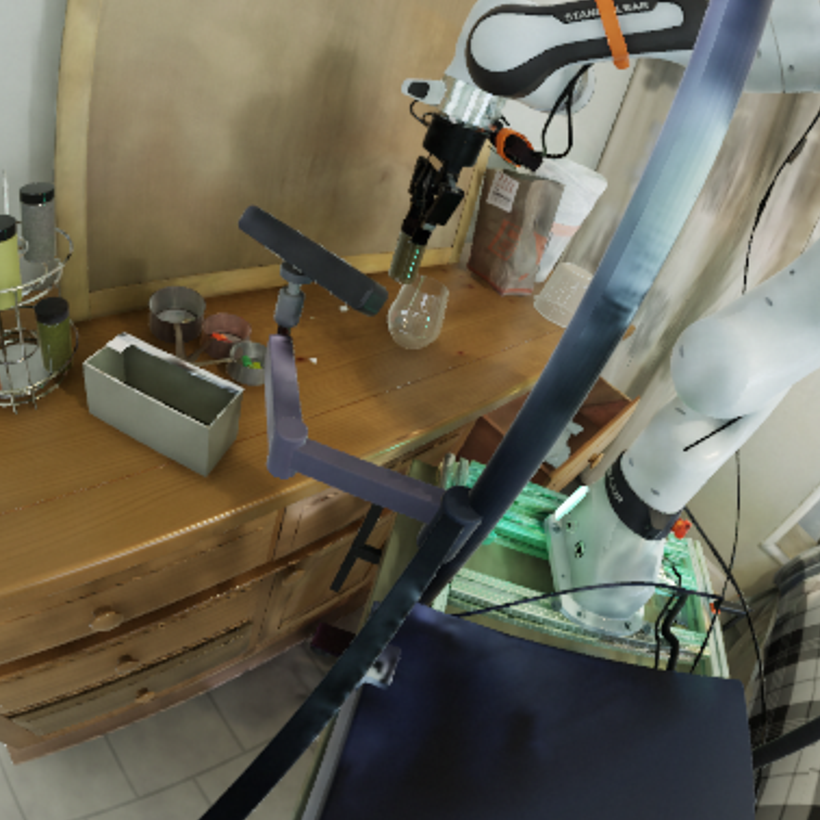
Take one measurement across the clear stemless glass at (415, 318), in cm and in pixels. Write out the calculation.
Actual span ≈ 12.5 cm
Edge pixels: (401, 346), (435, 280)
Span in the image = √((435 - 401)² + (346 - 280)²) = 74 px
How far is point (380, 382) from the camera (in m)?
0.705
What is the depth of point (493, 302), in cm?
105.0
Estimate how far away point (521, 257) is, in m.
1.028
